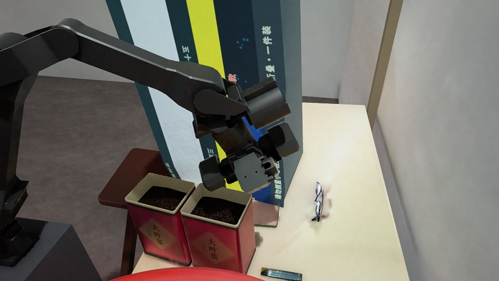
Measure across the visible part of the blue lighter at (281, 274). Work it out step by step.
True size ~ 9.0 cm
Endpoints: (260, 271), (302, 278)
Apparent size = sqrt((302 - 260)**2 + (278 - 271)**2) = 43 px
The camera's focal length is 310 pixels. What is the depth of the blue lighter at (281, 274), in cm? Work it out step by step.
Distance = focal length * true size / apparent size = 310 * 9.0 / 43 = 64.9 cm
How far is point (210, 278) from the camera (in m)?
0.45
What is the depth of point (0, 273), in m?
0.53
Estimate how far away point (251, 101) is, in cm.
46.8
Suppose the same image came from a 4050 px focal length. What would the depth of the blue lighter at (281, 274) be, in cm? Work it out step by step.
Distance = focal length * true size / apparent size = 4050 * 9.0 / 43 = 847.7 cm
